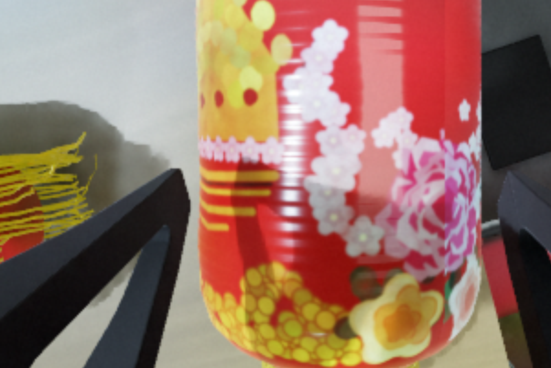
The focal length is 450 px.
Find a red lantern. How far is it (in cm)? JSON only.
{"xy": [324, 174], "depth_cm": 12.6}
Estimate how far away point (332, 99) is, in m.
0.12
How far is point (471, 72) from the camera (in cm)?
14.6
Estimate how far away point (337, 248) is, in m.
0.13
